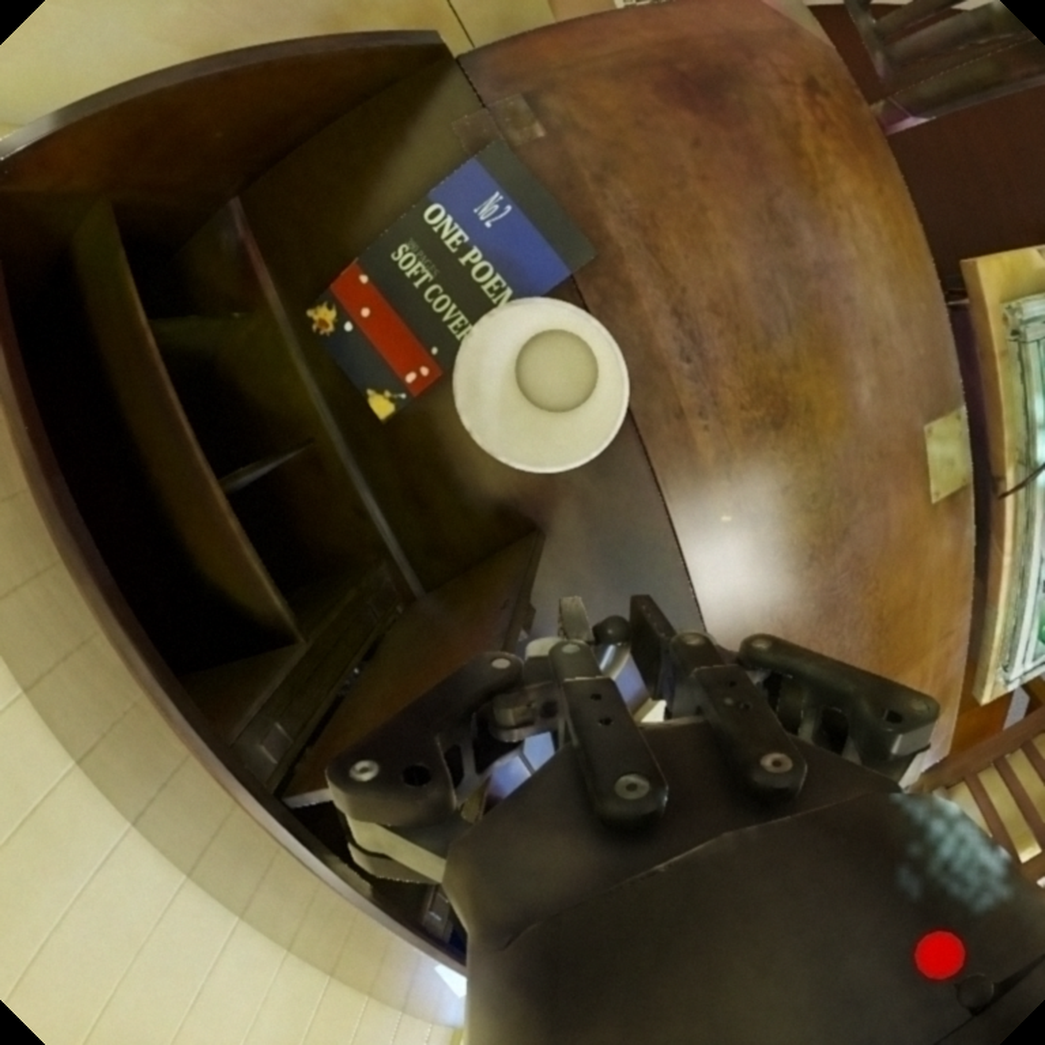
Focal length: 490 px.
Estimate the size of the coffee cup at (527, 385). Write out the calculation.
Actual span ≈ 8.9 cm
Endpoints: (453, 385), (628, 385)
Span in the image = 628 - 453 = 175 px
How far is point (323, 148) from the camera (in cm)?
29.0
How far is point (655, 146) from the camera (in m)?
0.273
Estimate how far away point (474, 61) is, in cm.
25.2
